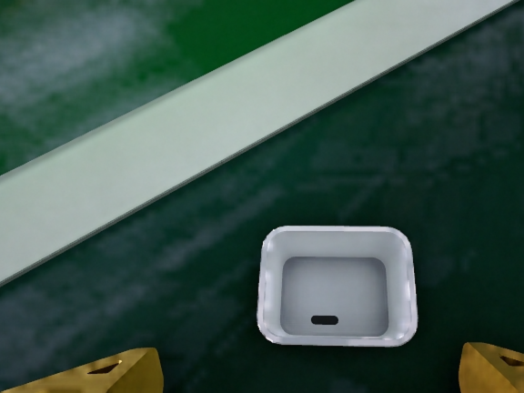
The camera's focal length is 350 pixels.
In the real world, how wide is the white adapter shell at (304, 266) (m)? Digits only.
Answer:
0.038
